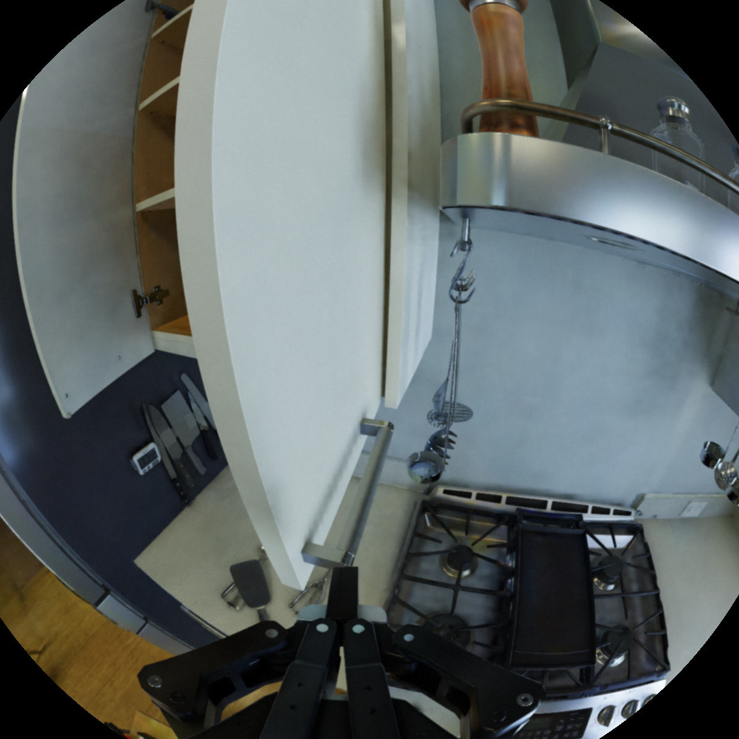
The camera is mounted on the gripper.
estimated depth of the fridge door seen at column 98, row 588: 424mm
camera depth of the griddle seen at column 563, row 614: 420mm
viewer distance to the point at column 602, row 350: 568mm
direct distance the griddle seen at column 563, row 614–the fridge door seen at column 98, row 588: 1179mm
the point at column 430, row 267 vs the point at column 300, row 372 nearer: The point at column 300, row 372
